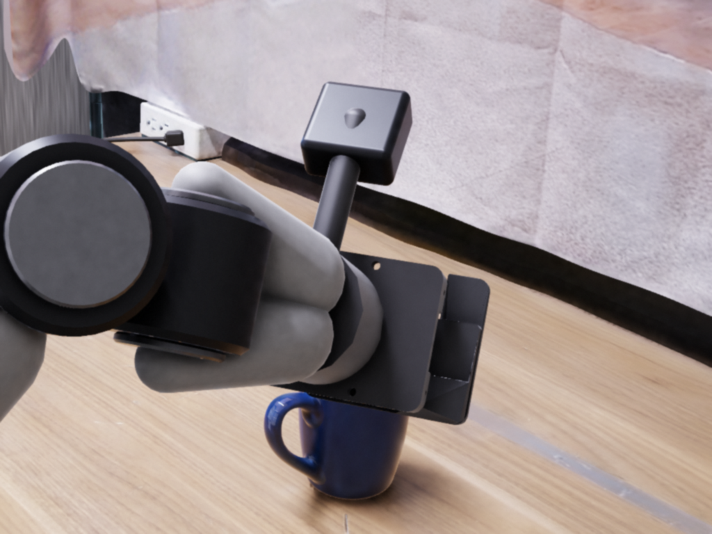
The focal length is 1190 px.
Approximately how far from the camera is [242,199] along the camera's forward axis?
44.4 centimetres

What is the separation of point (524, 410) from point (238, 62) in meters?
0.658

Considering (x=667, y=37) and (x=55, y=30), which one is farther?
(x=55, y=30)

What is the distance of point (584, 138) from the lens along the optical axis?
1122 mm

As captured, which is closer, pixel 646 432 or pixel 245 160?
pixel 646 432

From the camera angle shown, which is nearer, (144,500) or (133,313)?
(133,313)

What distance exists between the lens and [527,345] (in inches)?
44.72

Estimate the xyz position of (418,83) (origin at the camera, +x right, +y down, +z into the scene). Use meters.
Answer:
(0.067, -0.195, 1.263)

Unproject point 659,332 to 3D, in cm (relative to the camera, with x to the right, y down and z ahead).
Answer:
(29.4, 6.4, 115.2)

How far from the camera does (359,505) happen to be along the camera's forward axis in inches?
34.49

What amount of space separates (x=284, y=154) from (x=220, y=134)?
16.8 cm

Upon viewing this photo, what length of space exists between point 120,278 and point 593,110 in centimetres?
80.4

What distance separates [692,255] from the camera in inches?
41.89

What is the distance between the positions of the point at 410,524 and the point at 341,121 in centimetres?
41.5

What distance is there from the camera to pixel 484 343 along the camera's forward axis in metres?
1.134

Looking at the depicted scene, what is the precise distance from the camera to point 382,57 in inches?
50.69

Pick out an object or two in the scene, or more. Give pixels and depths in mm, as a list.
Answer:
- dark blue cup (362,444): 850 mm

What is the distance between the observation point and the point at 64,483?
2.886 feet
